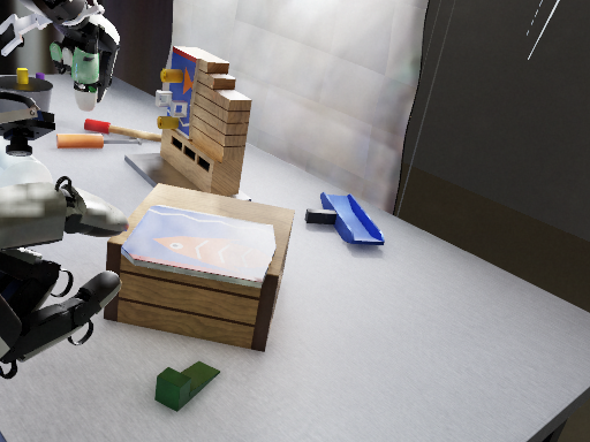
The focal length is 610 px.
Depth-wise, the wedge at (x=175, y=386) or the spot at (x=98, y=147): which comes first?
wedge at (x=175, y=386)
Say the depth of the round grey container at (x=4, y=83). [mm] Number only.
985
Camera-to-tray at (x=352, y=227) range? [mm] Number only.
830
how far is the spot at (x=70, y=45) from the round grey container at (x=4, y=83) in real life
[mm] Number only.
124
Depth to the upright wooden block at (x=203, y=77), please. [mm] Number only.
831
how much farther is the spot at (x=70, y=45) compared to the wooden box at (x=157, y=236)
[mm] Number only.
465
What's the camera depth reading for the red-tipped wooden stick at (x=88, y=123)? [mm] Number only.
1011
